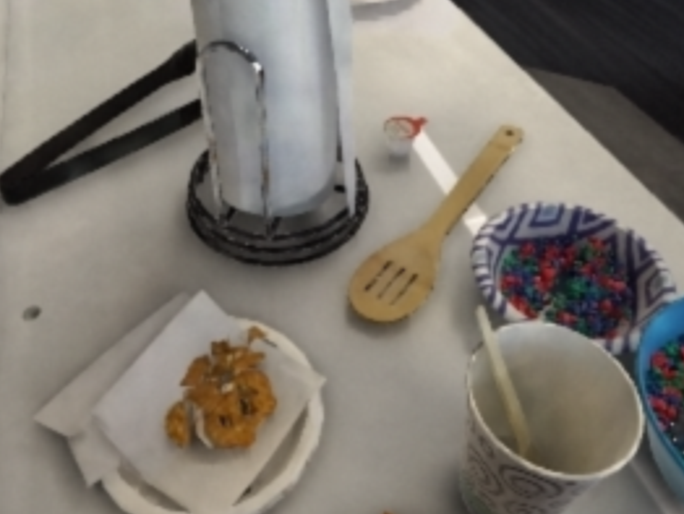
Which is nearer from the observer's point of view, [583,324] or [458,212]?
[583,324]

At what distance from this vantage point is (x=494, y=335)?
0.374 metres

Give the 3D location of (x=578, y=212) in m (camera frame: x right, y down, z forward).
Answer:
(0.198, -0.040, 0.553)

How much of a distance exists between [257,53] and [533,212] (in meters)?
0.274

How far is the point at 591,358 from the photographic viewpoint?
37.6cm

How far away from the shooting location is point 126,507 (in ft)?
1.322

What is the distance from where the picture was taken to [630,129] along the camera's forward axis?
6.964 feet

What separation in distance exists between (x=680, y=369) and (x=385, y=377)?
19.3cm

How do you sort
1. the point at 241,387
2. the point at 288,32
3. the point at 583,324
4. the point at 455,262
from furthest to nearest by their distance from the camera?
the point at 455,262
the point at 583,324
the point at 241,387
the point at 288,32

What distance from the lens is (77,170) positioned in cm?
60.5

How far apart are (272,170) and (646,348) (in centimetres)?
28.5

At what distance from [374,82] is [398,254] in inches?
10.81

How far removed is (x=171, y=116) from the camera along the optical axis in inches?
25.28

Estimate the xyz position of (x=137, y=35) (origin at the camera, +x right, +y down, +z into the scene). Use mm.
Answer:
(-265, -287, 801)

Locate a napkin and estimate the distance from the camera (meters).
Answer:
(129, 429), 0.422 meters

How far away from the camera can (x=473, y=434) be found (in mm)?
361

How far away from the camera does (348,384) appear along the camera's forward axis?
1.573 ft

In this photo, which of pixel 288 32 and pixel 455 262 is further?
pixel 455 262
